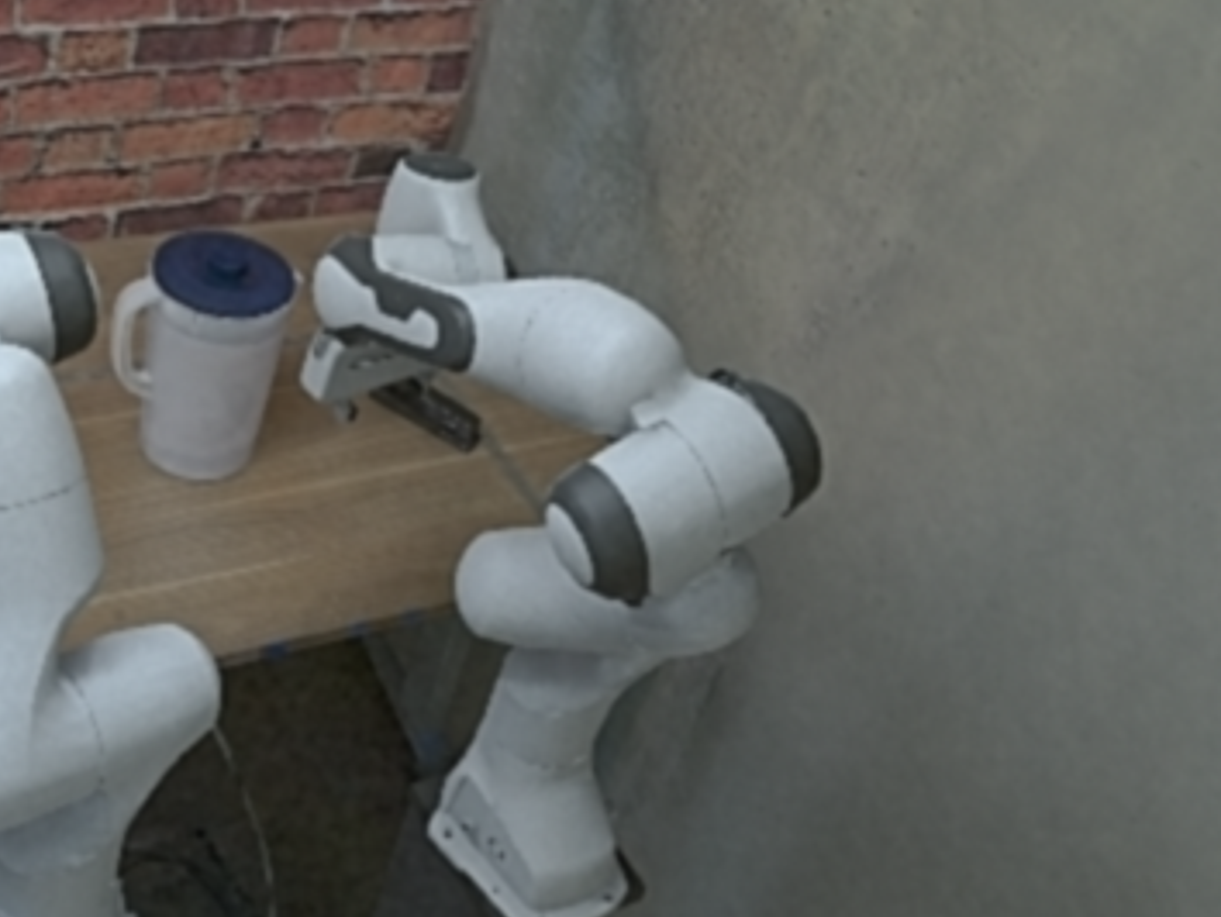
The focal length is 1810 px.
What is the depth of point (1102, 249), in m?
1.75
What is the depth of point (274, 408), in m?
2.27
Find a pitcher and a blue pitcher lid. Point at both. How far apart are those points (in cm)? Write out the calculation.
Pitcher: pixel (181, 387), depth ≈ 203.0 cm
Blue pitcher lid: pixel (239, 274), depth ≈ 199.5 cm
Gap across the image ≈ 14.3 cm
Depth gap = 203.0 - 199.5 = 3.5 cm
Total distance = √(gap across the image² + depth gap²) = √(14.3² + 3.5²) = 14.7 cm
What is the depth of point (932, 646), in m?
2.04
